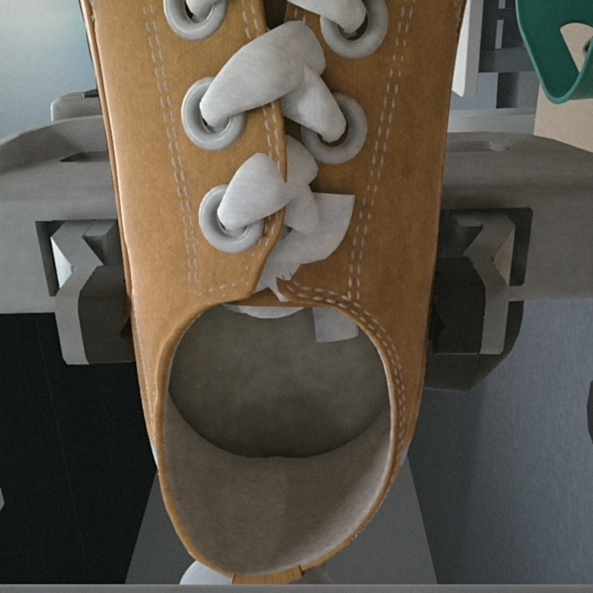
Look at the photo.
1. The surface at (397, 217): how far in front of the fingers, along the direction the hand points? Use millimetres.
50 millimetres
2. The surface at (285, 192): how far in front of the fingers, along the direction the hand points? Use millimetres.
38 millimetres
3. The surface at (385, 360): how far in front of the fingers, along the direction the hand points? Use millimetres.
45 millimetres
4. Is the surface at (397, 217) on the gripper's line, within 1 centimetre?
no
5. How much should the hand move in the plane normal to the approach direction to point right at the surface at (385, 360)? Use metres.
0.021 metres right, 0.026 metres down
